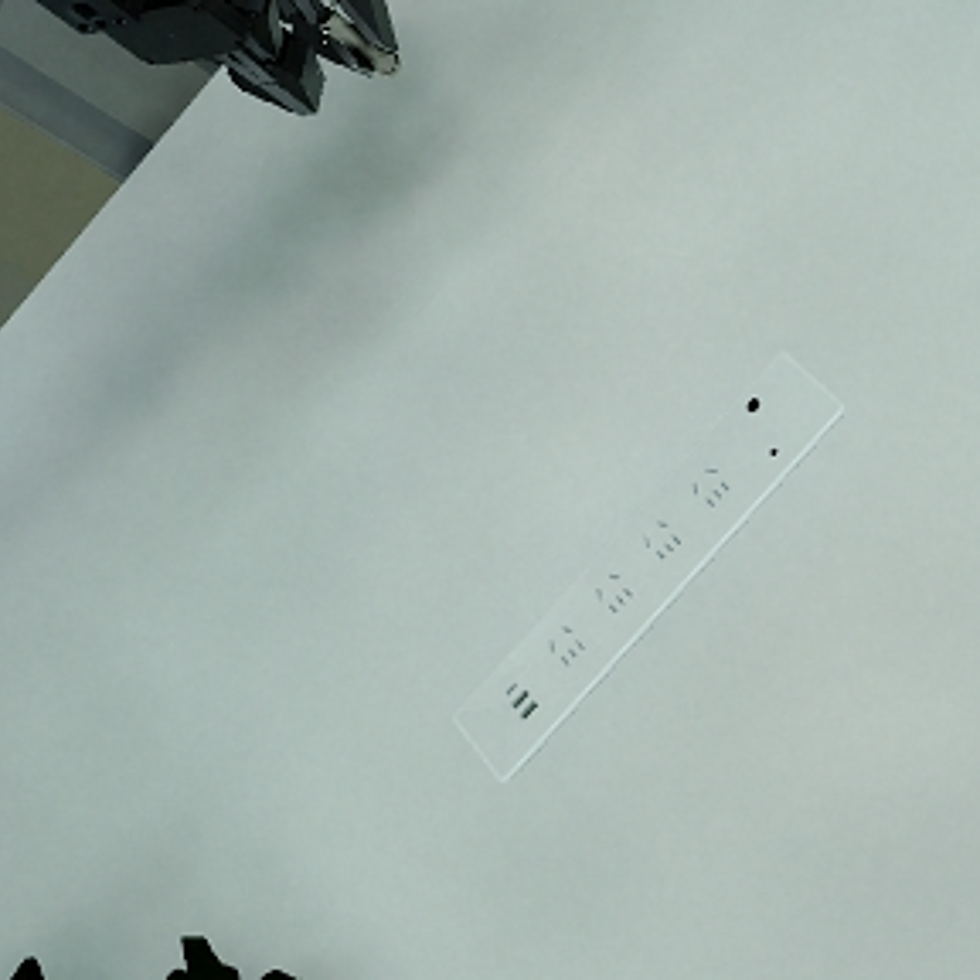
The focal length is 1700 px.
What's the depth of the white socket panel in this frame (cm)? No need to be exact. Leave out the unit.
97
Measure longest side of the white socket panel. Report lengths in cm. No need to be exact. Leave out the unit.
29
